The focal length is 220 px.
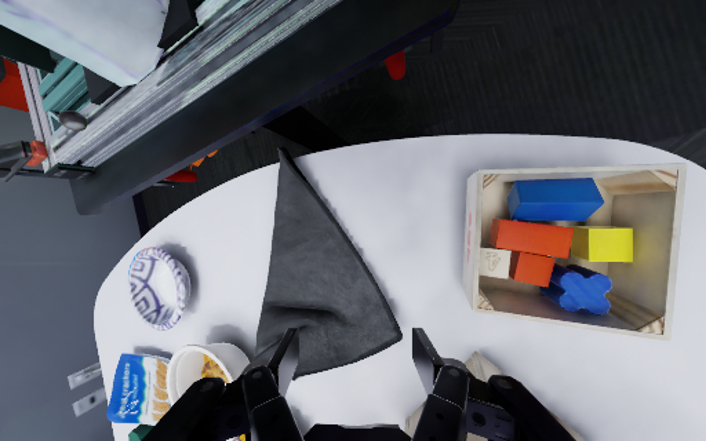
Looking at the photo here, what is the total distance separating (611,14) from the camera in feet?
2.45

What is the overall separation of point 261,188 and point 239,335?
0.848 feet

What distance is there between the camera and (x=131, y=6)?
0.19 m

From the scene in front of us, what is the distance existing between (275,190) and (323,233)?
108mm

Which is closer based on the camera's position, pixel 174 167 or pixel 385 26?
pixel 385 26

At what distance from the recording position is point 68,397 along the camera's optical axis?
3.629 feet

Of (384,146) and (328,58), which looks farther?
(384,146)

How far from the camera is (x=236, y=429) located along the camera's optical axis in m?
0.09

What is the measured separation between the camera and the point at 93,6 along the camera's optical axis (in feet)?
0.57

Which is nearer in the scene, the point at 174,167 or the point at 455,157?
the point at 455,157

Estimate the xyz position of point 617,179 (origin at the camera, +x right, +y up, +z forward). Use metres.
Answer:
(0.231, 0.036, 0.192)

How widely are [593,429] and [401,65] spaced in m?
0.48

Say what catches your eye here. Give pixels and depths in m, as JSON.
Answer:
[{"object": "long red block", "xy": [523, 234], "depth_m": 0.212}, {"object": "small yellow block", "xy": [615, 240], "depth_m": 0.190}, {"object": "blue clover block", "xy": [586, 290], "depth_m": 0.191}, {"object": "black cloth", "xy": [363, 324], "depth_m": 0.284}, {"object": "patterned bowl", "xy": [160, 290], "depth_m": 0.440}, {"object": "blue rectangular block", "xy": [566, 193], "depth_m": 0.195}]

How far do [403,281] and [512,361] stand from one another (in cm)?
14.5

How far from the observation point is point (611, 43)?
0.75 m

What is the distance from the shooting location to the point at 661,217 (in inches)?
6.57

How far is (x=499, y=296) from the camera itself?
0.749ft

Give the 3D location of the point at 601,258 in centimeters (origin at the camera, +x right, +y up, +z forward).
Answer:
(22.0, -3.4, 19.4)
